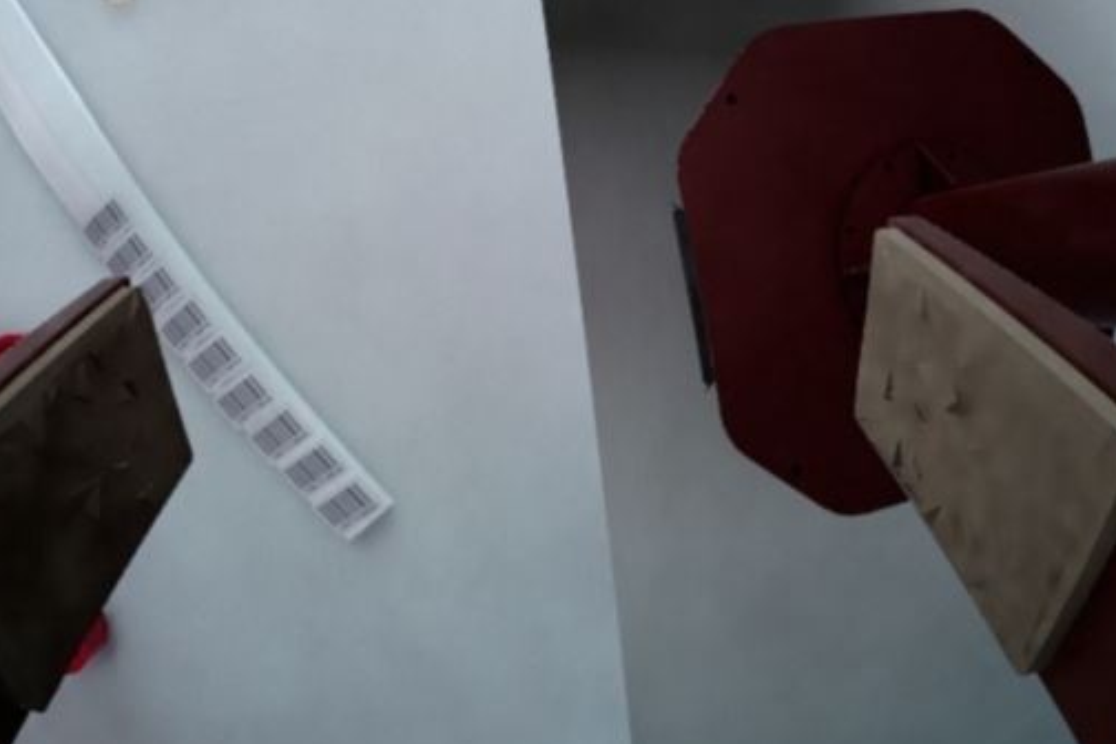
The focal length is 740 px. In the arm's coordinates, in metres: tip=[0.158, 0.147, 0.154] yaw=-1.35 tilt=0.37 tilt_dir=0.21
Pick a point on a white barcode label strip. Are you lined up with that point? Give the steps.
White barcode label strip: pixel (23, 87)
Where the gripper would land: (538, 297)
Offset right in the picture: about -0.215 m
Offset up in the picture: about 0.106 m
Picture right, in the arm's axes = (cos(yaw), sin(yaw)) = (cos(-1.35), sin(-1.35)) = (0.219, -0.976)
Picture up, in the arm's axes = (-sin(yaw), cos(yaw)) = (0.976, 0.219)
Move = offset right * picture right + offset up * picture up = -0.215 * (0.219, -0.976) + 0.106 * (0.976, 0.219) = (0.056, 0.233) m
Target = tip + move = (0.158, 0.147) + (0.056, 0.233) = (0.214, 0.380) m
Distance to move = sqrt(0.056^2 + 0.233^2) = 0.240 m
Lined up (within 0.02 m)? 0.240 >= 0.02, so no
